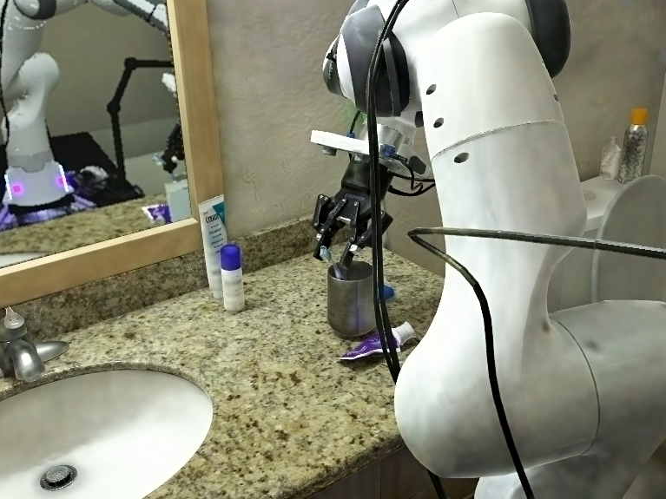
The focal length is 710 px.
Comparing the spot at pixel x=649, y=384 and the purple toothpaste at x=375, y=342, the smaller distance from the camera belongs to the spot at pixel x=649, y=384.
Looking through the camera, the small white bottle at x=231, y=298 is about 1255 mm away.
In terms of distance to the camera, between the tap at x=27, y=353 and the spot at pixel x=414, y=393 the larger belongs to the tap at x=27, y=353.
